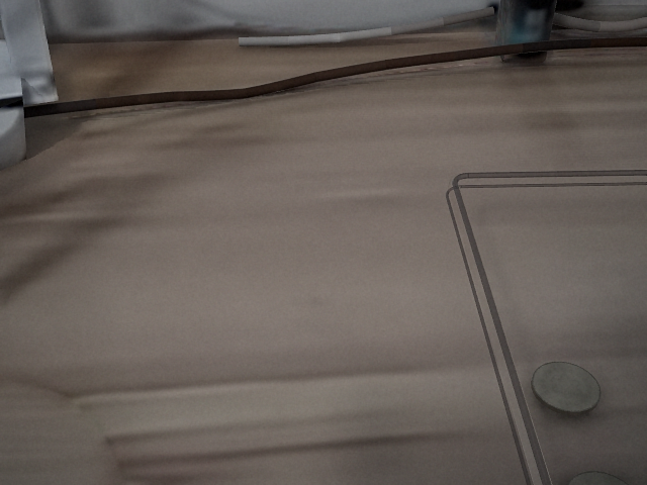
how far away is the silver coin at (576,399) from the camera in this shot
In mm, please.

approx. 278 mm

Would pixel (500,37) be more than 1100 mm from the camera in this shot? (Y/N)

N

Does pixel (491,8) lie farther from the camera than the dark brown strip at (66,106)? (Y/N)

Y

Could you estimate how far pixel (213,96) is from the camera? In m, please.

approx. 0.473 m

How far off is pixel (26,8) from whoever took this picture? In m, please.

approx. 0.416 m

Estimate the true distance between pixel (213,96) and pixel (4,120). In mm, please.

approx. 126 mm

